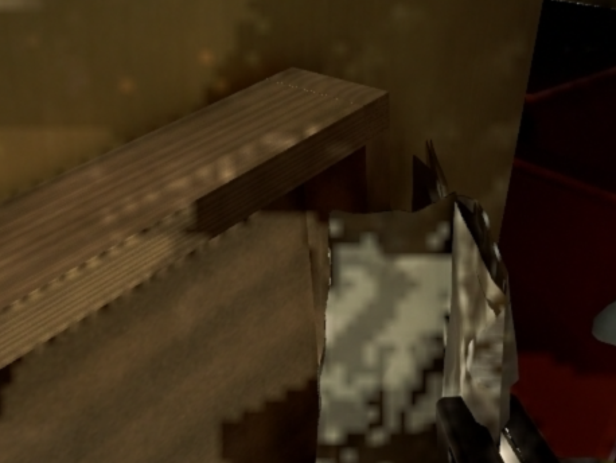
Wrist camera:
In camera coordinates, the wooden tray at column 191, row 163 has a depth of 12.9 cm.
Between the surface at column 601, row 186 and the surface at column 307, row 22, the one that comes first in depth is the surface at column 307, row 22.
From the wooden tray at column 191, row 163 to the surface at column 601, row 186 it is 79.7 cm.
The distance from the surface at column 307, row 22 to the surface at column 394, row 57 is 3.6 cm.
